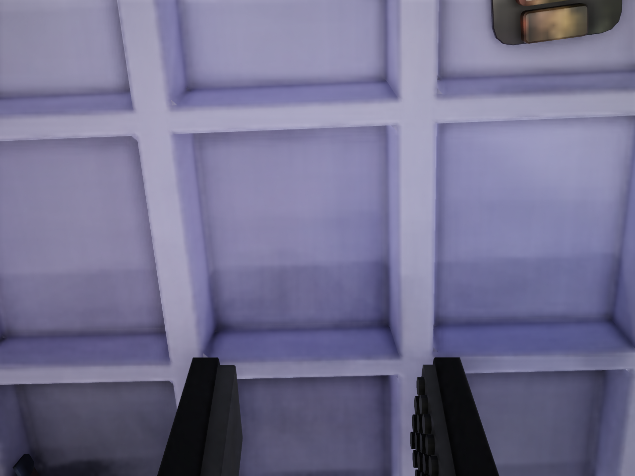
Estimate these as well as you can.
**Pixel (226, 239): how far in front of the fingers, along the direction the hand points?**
5.1 centimetres.

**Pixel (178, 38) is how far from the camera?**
14.7 centimetres.

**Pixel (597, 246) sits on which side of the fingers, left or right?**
Right.

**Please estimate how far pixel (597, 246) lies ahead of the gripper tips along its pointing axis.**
4.8 centimetres.

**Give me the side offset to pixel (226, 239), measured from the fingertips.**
2.3 centimetres to the left.

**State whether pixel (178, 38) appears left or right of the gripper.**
Left.

